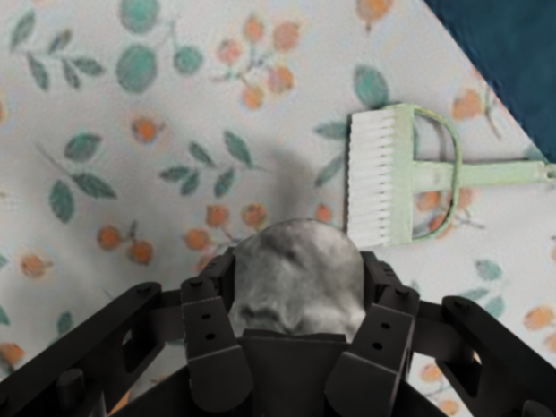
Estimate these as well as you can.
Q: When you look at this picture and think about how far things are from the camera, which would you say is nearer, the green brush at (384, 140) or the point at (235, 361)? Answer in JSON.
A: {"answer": "point at (235, 361)"}
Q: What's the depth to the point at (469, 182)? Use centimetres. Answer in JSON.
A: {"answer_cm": 19.6}
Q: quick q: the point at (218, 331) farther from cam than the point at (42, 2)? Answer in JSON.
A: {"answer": false}
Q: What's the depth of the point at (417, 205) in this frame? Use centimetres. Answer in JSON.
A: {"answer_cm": 21.4}
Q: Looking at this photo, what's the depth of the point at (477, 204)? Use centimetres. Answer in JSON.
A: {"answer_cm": 21.1}
